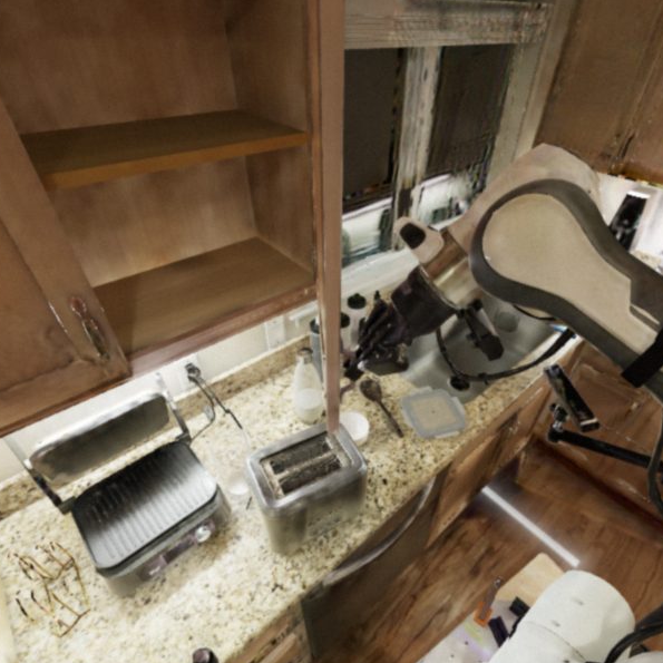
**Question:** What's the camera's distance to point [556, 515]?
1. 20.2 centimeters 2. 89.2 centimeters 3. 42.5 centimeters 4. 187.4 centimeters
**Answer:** 4

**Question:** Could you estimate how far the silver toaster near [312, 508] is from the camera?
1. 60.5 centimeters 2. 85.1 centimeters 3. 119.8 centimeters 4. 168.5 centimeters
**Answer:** 2

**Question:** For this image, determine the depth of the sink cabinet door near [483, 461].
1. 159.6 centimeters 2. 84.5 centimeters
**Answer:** 1

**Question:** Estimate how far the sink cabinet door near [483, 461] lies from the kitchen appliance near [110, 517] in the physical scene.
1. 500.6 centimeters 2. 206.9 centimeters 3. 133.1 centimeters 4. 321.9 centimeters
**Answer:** 3

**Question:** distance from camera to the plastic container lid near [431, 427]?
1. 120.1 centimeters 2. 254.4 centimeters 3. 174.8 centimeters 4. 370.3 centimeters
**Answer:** 1

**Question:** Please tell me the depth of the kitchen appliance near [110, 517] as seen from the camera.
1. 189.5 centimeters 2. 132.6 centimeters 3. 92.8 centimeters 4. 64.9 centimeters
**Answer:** 3

